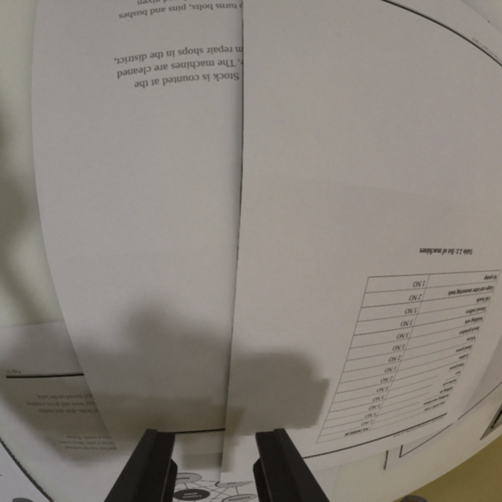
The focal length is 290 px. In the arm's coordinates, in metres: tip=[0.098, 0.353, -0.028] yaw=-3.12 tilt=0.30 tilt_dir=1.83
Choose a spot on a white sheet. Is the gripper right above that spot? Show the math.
White sheet: at (349, 286)
Going straight down, the gripper lands at: (211, 412)
Error right in the image ~ 0.055 m
Error up in the image ~ 0.066 m
Image right, in the arm's axes = (cos(yaw), sin(yaw)) = (cos(-3.12), sin(-3.12)) = (-1.000, -0.022)
Image up, in the arm's axes = (-sin(yaw), cos(yaw)) = (0.022, -1.000)
Move = error right * image right + error up * image up = 0.055 * (-1.000, -0.022) + 0.066 * (0.022, -1.000) = (-0.054, -0.067) m
New position = tip + move = (0.098, 0.353) + (-0.054, -0.067) = (0.044, 0.286) m
Length of the move = sqrt((-0.054)**2 + (-0.067)**2) = 0.086 m
Lined up (within 0.02 m)? 0.086 >= 0.02, so no
